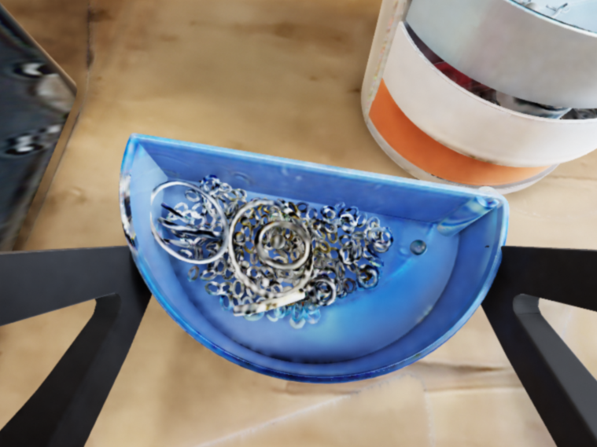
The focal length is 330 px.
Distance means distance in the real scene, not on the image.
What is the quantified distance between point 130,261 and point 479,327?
0.127 m

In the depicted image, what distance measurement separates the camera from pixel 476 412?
0.396 ft

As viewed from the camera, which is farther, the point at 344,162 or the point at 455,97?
the point at 344,162

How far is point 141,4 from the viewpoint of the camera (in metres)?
0.188

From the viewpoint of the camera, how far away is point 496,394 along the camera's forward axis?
0.402 feet

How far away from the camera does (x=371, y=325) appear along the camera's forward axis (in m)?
0.094

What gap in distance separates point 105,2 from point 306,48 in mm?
120

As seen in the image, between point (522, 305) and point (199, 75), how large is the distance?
0.557ft

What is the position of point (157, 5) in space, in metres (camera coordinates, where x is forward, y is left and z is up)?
(0.188, 0.080, 0.125)

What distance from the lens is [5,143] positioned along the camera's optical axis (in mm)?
125

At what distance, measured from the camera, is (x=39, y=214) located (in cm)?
14.7

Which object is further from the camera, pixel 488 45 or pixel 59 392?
pixel 488 45

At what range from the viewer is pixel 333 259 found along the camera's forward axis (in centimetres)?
9.8

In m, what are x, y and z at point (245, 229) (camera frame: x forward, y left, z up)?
(0.103, 0.017, -0.002)

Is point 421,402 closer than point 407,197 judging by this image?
No

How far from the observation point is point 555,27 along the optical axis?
0.076 m

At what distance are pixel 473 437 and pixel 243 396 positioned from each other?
8.4 centimetres
